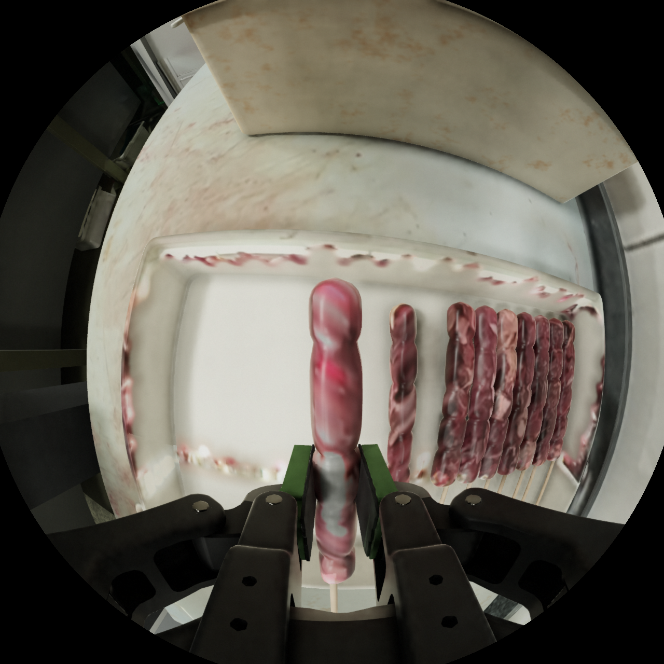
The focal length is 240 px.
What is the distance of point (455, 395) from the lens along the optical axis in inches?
6.06

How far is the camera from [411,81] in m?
0.10

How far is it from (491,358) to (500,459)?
0.323 feet

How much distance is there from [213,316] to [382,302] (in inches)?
5.05

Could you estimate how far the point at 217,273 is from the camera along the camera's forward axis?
0.556 feet

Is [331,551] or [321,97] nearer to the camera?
[331,551]

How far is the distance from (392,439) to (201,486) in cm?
17.5

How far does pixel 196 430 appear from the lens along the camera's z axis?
169 millimetres

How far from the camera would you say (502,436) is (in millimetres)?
150

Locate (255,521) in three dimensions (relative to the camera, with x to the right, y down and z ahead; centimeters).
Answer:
(-1.7, 4.3, 4.1)

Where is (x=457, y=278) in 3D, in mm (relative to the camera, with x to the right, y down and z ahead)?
(88, -37, 151)

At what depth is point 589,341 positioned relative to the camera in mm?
140

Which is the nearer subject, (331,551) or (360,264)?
(331,551)

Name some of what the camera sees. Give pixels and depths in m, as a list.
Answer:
- meat skewer [343, 362]: 0.075 m

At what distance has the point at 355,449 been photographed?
0.08m

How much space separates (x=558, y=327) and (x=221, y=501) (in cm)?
34.9

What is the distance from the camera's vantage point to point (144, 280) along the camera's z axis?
13.2cm

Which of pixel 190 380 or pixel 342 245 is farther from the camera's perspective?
pixel 190 380
